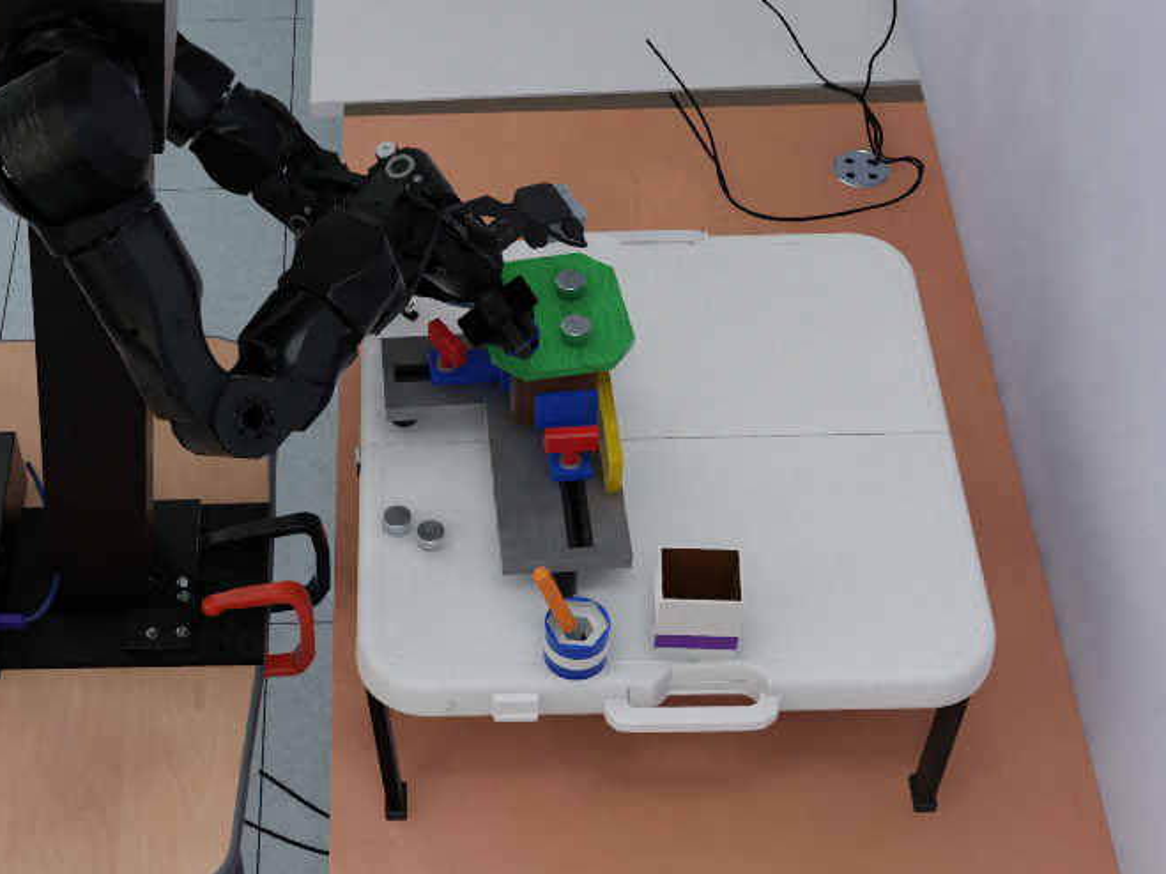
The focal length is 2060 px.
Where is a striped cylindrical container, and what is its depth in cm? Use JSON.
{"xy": [575, 664], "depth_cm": 164.3}
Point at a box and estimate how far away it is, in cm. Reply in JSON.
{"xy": [683, 590], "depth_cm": 168.5}
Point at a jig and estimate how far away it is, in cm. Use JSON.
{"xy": [574, 505], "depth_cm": 171.4}
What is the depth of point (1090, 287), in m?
1.837
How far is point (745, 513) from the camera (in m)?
1.763
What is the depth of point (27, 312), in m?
3.301
